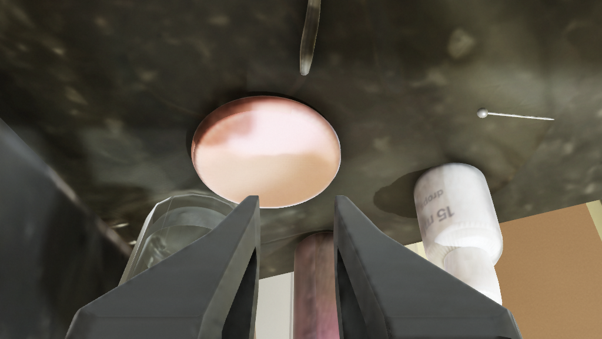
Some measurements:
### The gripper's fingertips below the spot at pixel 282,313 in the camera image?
nope

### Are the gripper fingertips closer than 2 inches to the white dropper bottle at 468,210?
nope

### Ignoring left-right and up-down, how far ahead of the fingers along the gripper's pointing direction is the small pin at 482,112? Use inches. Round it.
3 inches

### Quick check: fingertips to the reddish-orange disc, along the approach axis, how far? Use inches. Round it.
3 inches

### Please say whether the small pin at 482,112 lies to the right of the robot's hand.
yep

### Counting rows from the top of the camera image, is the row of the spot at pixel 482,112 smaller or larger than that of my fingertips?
smaller

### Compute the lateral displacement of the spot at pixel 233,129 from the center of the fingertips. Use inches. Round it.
left by 1 inch

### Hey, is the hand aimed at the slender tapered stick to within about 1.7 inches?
yep

